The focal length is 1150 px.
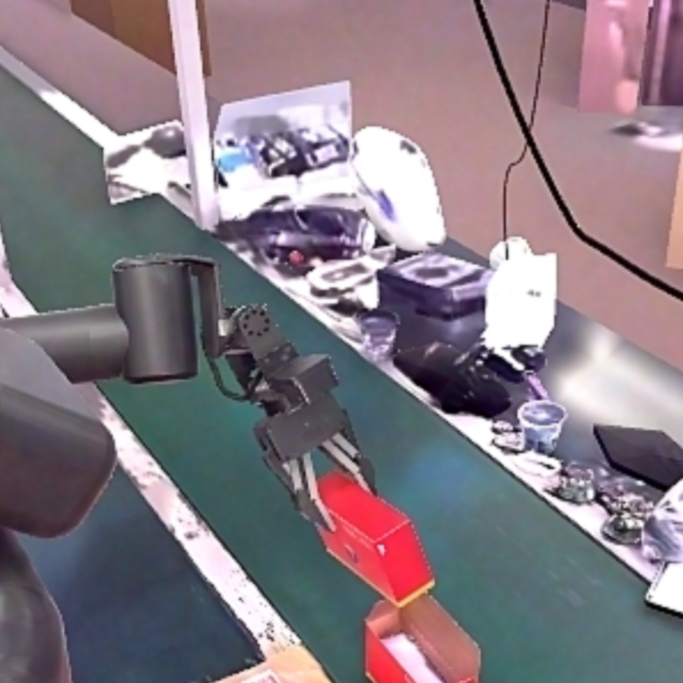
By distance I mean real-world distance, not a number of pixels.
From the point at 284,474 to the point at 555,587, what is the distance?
0.452m

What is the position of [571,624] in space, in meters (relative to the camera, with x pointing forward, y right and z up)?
(1.361, 0.272, -0.335)

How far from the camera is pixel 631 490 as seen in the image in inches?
60.96

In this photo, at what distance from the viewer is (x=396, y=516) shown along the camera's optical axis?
3.606ft

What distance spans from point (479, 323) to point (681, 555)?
0.659 meters

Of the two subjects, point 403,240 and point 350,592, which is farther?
point 403,240

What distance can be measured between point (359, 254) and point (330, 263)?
2.24 inches

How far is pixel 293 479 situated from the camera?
114.7cm

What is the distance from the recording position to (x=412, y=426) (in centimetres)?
172.8

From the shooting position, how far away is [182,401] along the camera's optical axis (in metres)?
1.814

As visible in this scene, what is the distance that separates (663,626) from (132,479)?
743 mm

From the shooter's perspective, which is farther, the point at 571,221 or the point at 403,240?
the point at 403,240

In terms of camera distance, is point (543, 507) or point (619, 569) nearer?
point (619, 569)

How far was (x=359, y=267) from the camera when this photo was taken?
2.119 m

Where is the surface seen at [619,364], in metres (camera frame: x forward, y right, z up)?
(1.846, 0.429, -0.040)

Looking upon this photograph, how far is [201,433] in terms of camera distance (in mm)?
1734

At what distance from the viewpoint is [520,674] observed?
1293 millimetres

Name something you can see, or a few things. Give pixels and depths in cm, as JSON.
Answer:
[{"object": "red box", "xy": [375, 518], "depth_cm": 110.7}]
